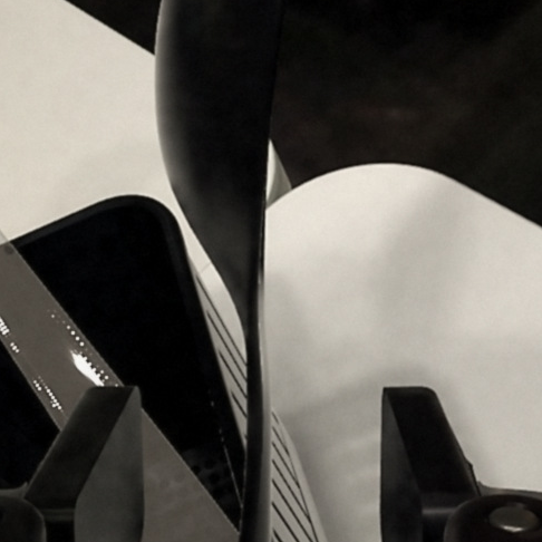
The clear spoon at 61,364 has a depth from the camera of 21.7 cm.
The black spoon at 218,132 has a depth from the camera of 10.5 cm.
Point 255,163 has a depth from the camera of 10.2 cm.
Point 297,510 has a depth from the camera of 23.8 cm.
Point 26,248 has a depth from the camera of 22.4 cm.
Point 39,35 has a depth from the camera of 48.3 cm.
